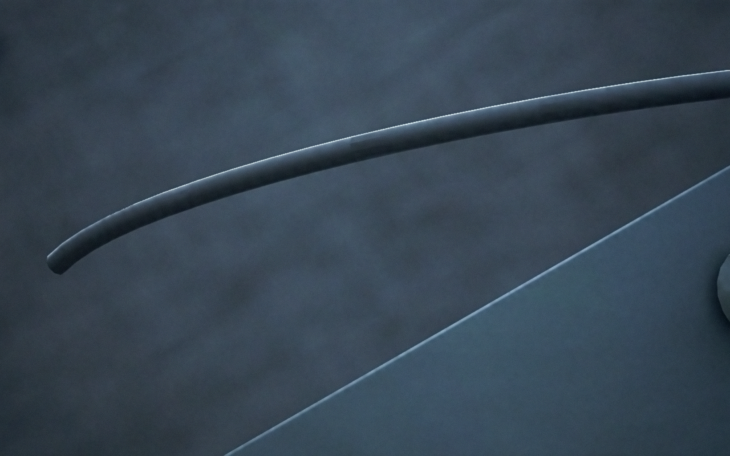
Looking through the camera, point <216, 439> is about 1.24 m away.
The real-world distance between point <708, 147> and point <332, 219> is approximately 0.24 m.
Measured from the camera, point <708, 147> sits behind point <672, 414> by 0.80 m.
The camera's distance to point <153, 365> comes out to 1.25 m.
The camera's distance to point <332, 219> is greater than its distance to point <226, 176> by 0.83 m.
From where the picture was taken, point <482, 290> is about 1.25 m away.
Taking depth into account, point <482, 290> and point <216, 439> are 0.18 m apart.
